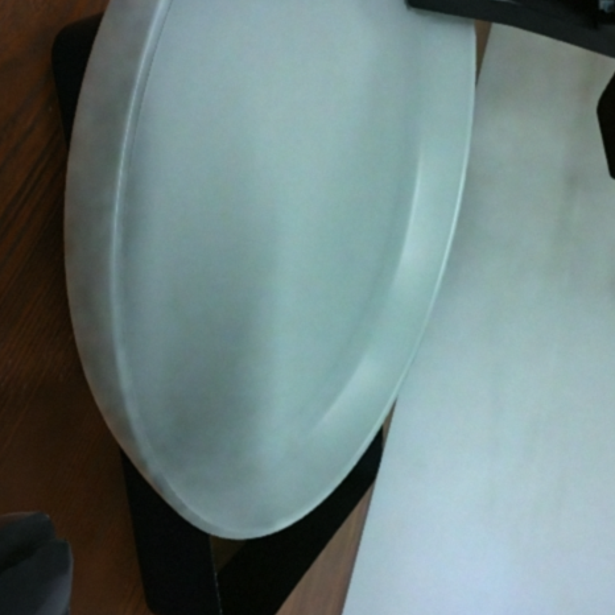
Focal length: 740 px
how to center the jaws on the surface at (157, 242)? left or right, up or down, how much 0.051 m to the left / 0.010 m up
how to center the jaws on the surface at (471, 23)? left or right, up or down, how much 0.023 m to the right / 0.058 m up
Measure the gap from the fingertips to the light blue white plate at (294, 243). about 0.152 m
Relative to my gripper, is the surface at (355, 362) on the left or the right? left
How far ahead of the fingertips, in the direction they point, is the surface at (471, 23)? about 0.208 m
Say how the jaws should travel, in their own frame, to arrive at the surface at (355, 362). 0.017 m to the left / 0.058 m down / 0.190 m forward
